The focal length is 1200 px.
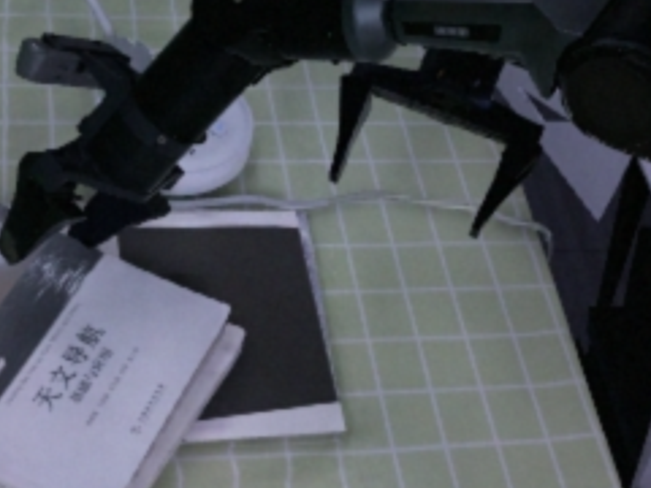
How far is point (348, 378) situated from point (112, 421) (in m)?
0.192

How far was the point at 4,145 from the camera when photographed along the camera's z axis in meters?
0.984

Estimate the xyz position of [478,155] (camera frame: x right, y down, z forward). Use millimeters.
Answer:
(136, -79, 1075)

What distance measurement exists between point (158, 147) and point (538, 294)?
0.364 metres

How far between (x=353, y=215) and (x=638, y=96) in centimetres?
43.3

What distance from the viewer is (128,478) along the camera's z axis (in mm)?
758

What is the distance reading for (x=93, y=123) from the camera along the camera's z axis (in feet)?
2.569

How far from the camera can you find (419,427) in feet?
2.870

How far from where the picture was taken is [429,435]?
872 mm

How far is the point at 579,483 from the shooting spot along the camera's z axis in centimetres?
86.8

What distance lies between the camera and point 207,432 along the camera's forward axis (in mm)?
831

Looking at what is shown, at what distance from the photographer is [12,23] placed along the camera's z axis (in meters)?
1.084

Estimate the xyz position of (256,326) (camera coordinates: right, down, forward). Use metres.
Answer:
(-0.052, 0.062, 0.897)

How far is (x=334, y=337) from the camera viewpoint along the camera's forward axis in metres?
0.914

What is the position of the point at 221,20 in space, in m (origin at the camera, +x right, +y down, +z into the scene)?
(-0.064, -0.137, 0.728)
